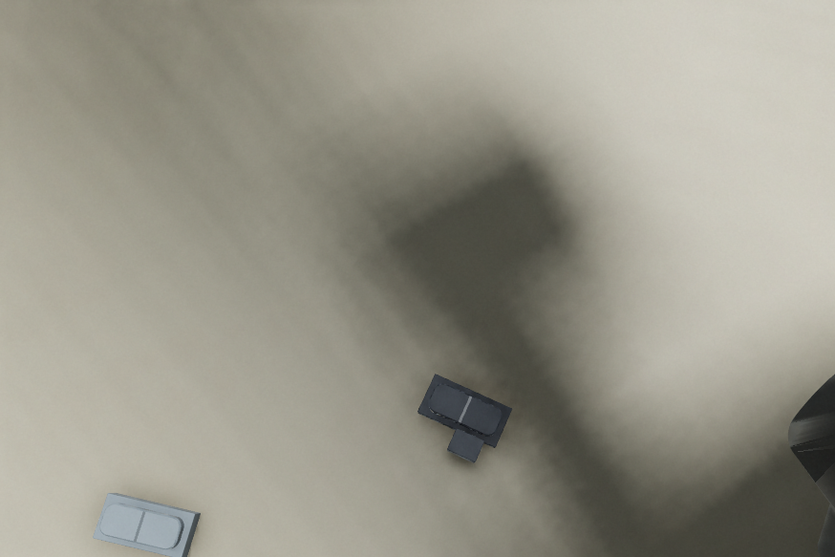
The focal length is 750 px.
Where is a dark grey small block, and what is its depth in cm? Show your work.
Location: (467, 443)
Edges: (421, 403), (499, 438)
Span in pixels = sqrt((499 - 421)**2 + (438 - 403)**2) = 85 px
True span ~ 1.6 cm
Depth = focal length * true span / span in pixels = 750 * 1.6 / 85 = 14.1 cm
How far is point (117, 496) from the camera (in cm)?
13.1
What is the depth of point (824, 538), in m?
0.099
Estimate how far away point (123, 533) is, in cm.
12.8
